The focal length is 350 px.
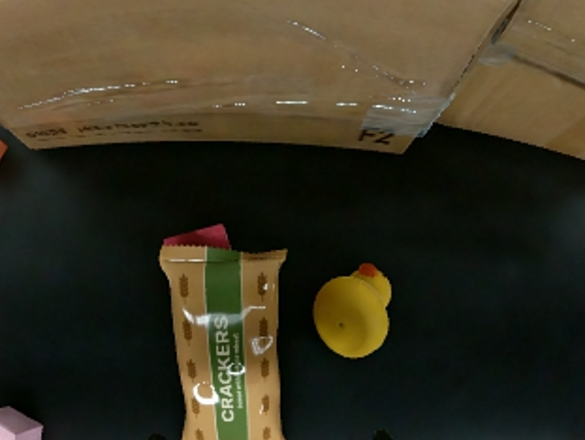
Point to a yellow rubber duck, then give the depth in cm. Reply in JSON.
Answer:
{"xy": [341, 326], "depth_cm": 18.2}

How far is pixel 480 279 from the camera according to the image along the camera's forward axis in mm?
223

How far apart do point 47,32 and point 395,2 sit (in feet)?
0.508

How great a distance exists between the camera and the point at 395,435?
185mm

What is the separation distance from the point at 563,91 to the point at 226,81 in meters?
0.229

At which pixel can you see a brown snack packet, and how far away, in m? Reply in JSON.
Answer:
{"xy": [224, 386], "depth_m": 0.161}

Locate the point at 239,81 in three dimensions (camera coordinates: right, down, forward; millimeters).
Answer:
(-26, -73, 171)

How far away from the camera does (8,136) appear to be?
0.773ft

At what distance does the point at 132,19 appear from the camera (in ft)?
0.408

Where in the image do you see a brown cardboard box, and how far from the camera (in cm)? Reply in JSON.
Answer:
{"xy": [405, 4], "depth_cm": 11.8}

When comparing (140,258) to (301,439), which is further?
(140,258)

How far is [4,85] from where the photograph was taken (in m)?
0.147

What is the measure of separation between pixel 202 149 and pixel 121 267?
10.0cm

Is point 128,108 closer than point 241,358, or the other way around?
point 241,358

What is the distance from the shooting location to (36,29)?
116 mm

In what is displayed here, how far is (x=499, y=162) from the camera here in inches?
10.17

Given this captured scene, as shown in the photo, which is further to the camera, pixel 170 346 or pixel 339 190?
pixel 339 190

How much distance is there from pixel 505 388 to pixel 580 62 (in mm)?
224

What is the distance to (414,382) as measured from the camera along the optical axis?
0.646 feet

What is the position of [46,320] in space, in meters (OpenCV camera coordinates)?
(-0.169, 0.066, 0.190)
